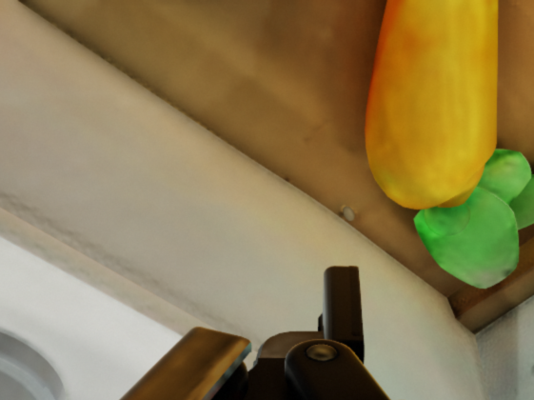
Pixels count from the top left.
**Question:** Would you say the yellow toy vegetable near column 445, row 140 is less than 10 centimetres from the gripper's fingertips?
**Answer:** yep

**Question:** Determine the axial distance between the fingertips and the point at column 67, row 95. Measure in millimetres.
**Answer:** approximately 65 millimetres

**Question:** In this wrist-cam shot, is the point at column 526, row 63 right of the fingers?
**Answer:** yep

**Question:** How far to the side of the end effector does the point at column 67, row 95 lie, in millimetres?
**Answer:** left: 109 millimetres

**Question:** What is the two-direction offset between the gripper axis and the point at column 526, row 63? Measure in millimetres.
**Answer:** right: 33 millimetres and up: 40 millimetres

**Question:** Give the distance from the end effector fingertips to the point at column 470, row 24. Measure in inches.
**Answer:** approximately 3.3 inches

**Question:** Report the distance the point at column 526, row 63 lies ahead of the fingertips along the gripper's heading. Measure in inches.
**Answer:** approximately 3.9 inches

